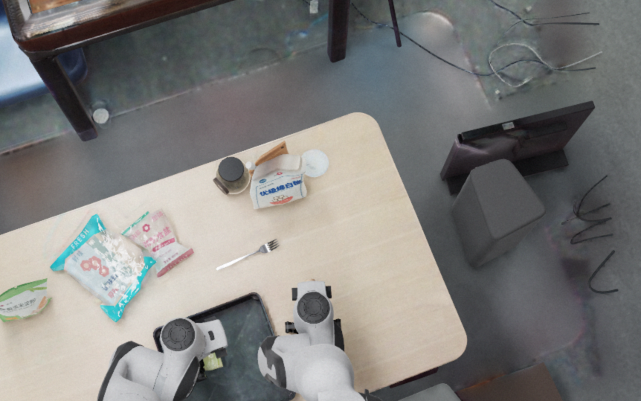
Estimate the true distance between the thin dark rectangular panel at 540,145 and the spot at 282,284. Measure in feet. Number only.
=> 3.6
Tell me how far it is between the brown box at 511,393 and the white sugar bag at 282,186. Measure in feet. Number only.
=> 3.5
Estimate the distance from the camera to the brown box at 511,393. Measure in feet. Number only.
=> 9.4
